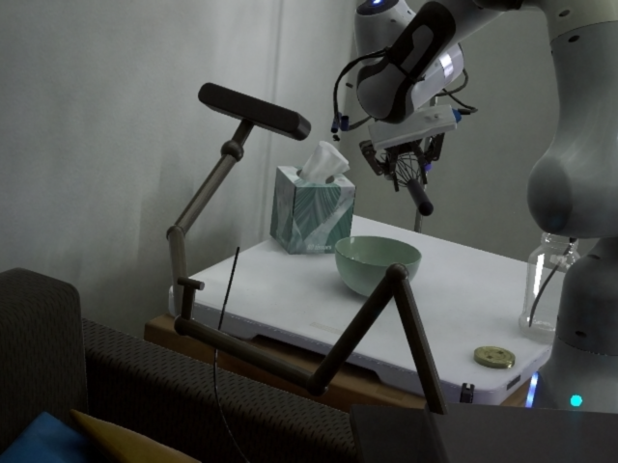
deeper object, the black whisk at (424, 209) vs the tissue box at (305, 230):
the tissue box
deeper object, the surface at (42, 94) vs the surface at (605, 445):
the surface at (42, 94)
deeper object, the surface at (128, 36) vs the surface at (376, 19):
the surface at (128, 36)
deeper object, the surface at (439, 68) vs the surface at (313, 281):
the surface at (313, 281)
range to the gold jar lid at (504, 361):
8 ft
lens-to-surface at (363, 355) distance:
8 ft
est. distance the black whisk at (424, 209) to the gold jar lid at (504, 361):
1 ft
